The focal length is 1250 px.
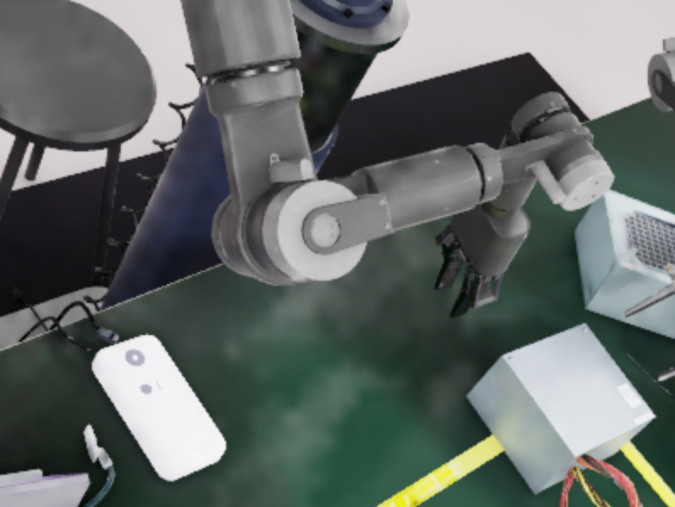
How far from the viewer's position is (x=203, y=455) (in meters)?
1.22

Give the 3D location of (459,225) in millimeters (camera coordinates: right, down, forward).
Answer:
(134, -31, 1362)

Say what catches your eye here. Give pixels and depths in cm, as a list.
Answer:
- stool (46, 97): 189.7 cm
- white rounded box (175, 417): 123.9 cm
- grey power supply (536, 426): 137.9 cm

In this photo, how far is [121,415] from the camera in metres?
1.24

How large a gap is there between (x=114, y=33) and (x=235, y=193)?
3.804 ft

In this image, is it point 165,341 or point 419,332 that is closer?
point 165,341

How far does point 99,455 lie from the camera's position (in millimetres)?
1196

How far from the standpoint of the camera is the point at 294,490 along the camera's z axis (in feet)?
4.18

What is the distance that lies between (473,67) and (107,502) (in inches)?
89.47

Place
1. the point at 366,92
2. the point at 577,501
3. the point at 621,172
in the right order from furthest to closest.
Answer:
the point at 366,92 → the point at 621,172 → the point at 577,501

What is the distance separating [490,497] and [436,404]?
12.6 centimetres

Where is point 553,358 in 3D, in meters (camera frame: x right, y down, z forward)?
(0.249, 0.121, 1.429)

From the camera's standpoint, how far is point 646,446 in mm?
1529

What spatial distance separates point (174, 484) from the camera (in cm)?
122.1

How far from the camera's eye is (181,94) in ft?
8.96

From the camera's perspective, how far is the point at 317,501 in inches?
50.26

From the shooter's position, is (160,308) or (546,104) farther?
(160,308)

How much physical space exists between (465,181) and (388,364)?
394 millimetres
